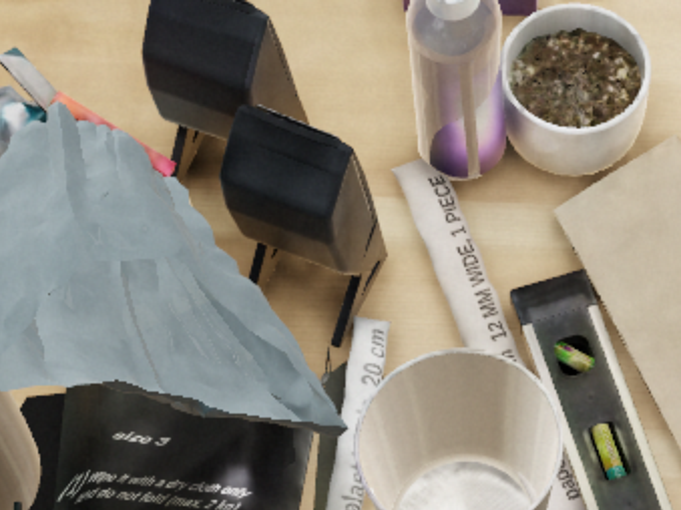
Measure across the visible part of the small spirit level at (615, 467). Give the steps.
True size ≈ 4.2 cm
Opposite edges: (576, 482), (652, 455)
Size in the image = √((652 - 576)² + (482 - 455)²) = 81 px
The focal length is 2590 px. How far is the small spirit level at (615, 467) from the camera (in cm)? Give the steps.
Depth = focal length · true size / size in the image = 2590 · 4.2 / 81 = 134.3 cm
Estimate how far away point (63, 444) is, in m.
1.360
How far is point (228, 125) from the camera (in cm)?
132.8
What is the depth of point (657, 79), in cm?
144.8
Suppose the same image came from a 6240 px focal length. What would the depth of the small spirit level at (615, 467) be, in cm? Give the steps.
Depth = focal length · true size / size in the image = 6240 · 4.2 / 81 = 323.6 cm
